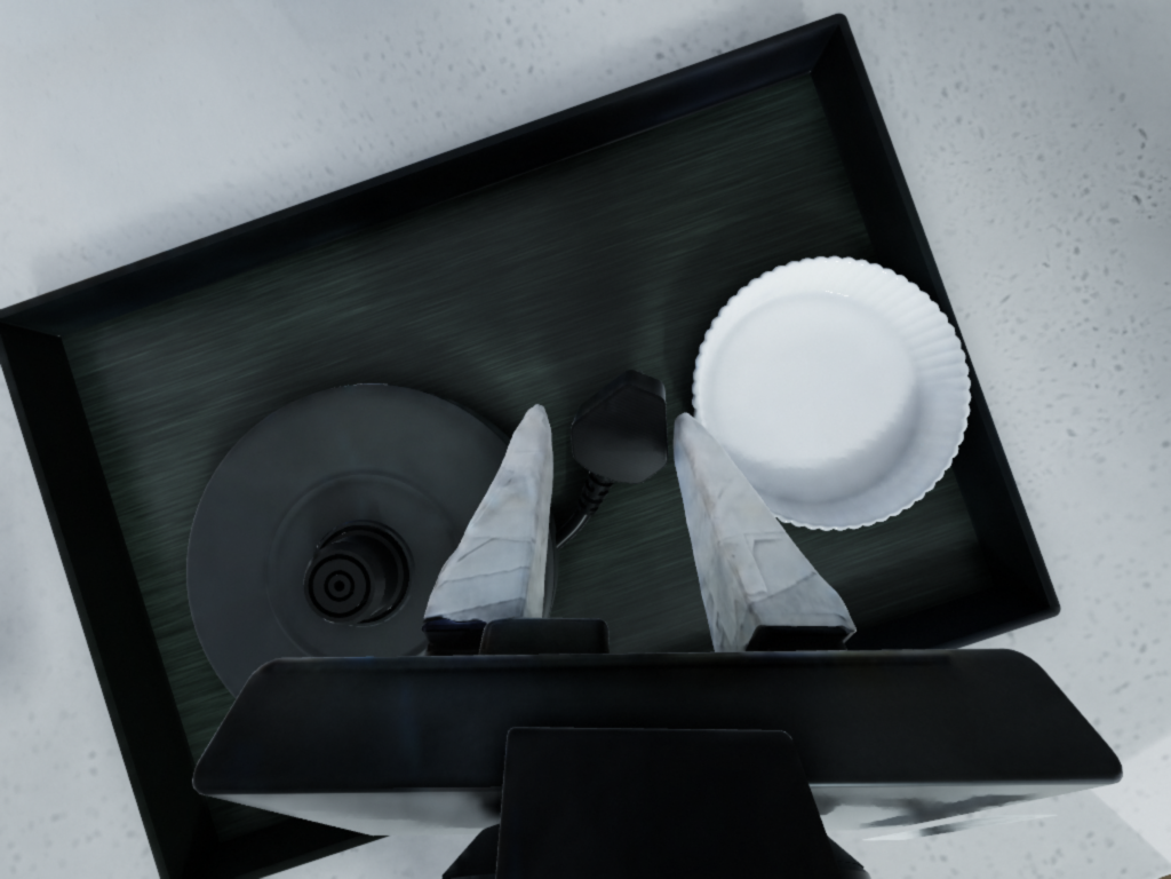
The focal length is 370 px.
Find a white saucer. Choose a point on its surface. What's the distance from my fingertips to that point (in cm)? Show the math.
Where the fingertips would meet: at (612, 419), depth ≈ 13.3 cm
White saucer: at (820, 351), depth ≈ 15.2 cm
Forward = object depth − fingertip depth = 15.2 − 13.3 = 1.9 cm
Right of the fingertips ≈ 8.6 cm
Down from the fingertips ≈ -2.9 cm
Total distance = √(forward² + right² + down²) = √(1.9² + 8.6² + (-2.9)²) = 9.3 cm
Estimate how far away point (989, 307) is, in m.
0.159
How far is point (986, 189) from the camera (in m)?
0.159
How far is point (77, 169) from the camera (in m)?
0.167
